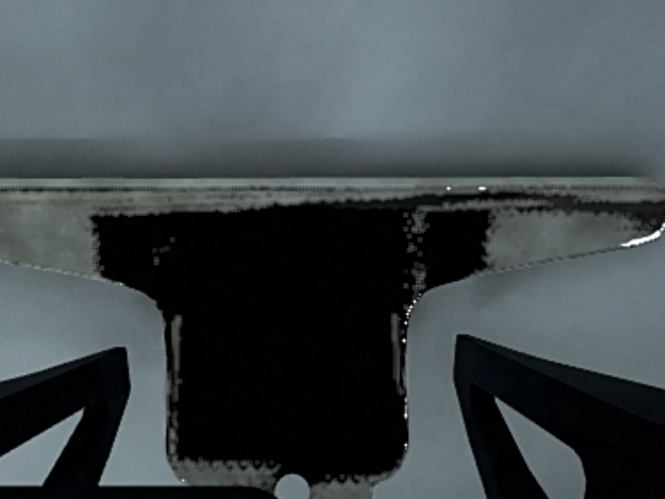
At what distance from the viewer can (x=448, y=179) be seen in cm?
11.4

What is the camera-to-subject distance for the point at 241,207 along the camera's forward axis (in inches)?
4.36

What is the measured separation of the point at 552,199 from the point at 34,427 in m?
0.116

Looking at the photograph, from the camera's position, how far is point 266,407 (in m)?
0.120

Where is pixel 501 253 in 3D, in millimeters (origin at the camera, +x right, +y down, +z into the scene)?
(39, 1, 118)

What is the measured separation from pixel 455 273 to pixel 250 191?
5.1cm

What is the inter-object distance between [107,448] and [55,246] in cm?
5.1

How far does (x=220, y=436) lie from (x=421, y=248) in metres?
0.064

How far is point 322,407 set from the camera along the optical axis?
12.0 centimetres

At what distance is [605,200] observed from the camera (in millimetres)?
115

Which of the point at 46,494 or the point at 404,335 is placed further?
the point at 404,335

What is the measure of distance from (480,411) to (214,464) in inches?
2.52

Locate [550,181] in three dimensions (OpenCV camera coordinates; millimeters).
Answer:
(50, -16, 115)

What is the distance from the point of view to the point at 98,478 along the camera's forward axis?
0.400ft

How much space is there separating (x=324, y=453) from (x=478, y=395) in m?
0.040

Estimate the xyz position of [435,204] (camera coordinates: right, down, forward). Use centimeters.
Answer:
(2.3, -1.1, 11.3)

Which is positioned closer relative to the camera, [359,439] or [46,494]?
[46,494]

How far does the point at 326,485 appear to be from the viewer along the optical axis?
122mm

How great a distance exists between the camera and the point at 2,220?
0.109 meters

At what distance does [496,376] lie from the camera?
112mm
